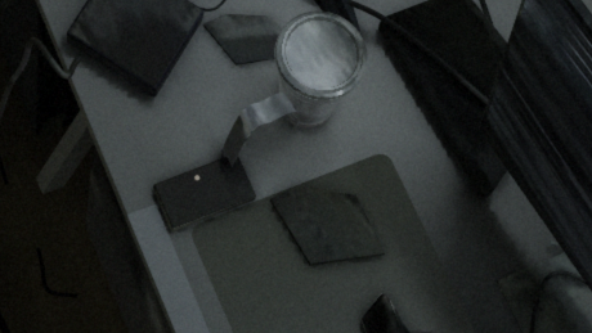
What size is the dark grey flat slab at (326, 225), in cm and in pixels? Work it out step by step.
True size: about 9.5 cm
Endpoints: (306, 185), (344, 260)
Size in the image = sqrt((344 - 306)^2 + (260 - 185)^2) = 84 px
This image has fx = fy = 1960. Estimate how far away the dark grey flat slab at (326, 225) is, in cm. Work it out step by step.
Depth = focal length * true size / size in the image = 1960 * 9.5 / 84 = 221.7 cm
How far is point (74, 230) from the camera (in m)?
2.936
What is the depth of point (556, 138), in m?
1.986
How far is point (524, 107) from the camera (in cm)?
202.2
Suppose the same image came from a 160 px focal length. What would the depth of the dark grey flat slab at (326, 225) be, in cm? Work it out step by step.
Depth = focal length * true size / size in the image = 160 * 9.5 / 84 = 18.1 cm
